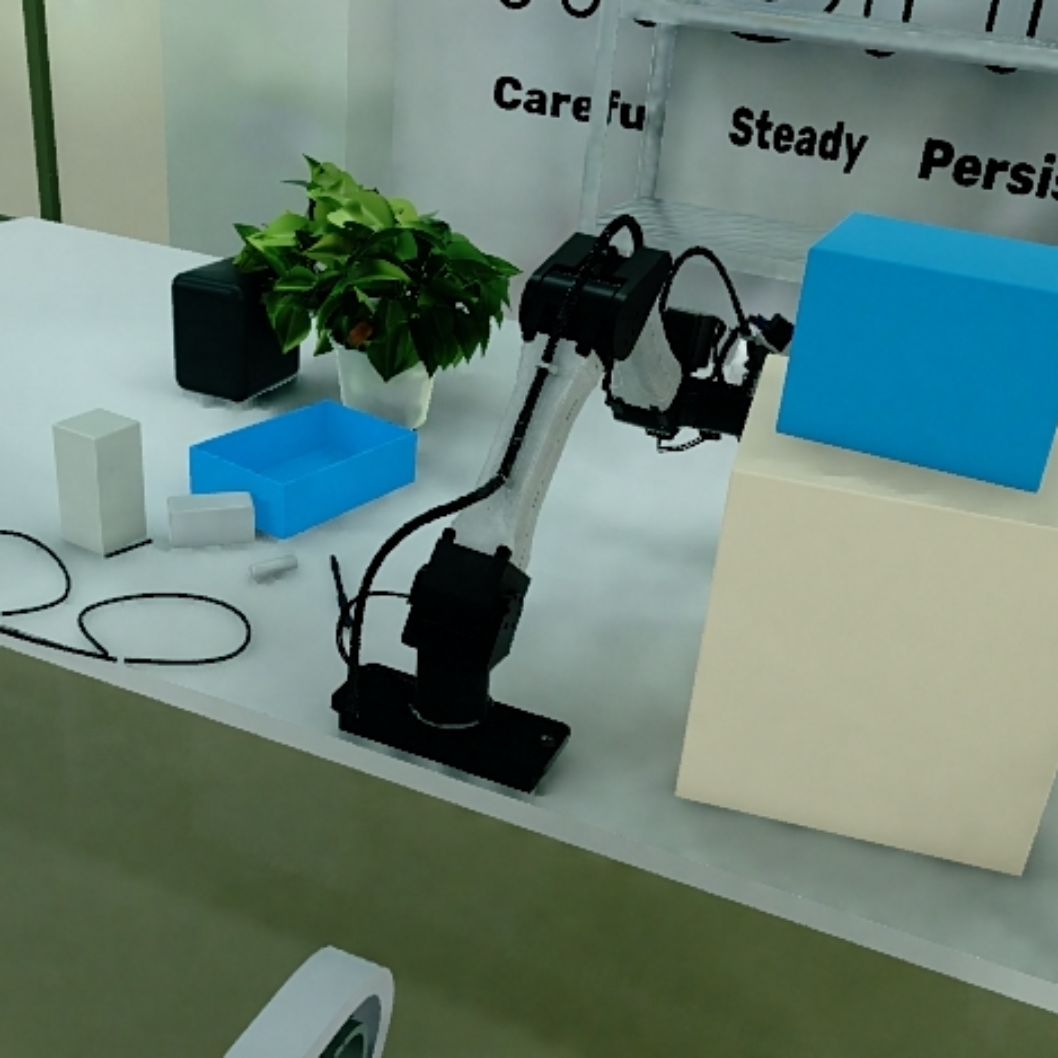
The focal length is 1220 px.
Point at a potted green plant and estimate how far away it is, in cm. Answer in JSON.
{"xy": [400, 328], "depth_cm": 157.3}
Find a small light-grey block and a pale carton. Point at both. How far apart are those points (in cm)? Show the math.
Small light-grey block: at (233, 519), depth ≈ 131.5 cm
Pale carton: at (89, 459), depth ≈ 123.2 cm
Gap across the image ≈ 13.8 cm
Depth gap = 131.5 - 123.2 = 8.3 cm
Straight-line distance = sqrt(gap across the image^2 + depth gap^2) = sqrt(13.8^2 + 8.3^2) = 16.1 cm
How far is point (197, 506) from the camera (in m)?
1.302
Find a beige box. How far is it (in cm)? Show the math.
Location: (896, 704)
Edges: (855, 838), (940, 471)
Span in the image = sqrt((940 - 855)^2 + (838 - 471)^2) = 377 px
Physical span ≈ 30.7 cm
Depth = focal length * physical span / span in the image = 1220 * 30.7 / 377 = 99.3 cm
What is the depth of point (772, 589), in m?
0.915
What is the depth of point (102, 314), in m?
1.988
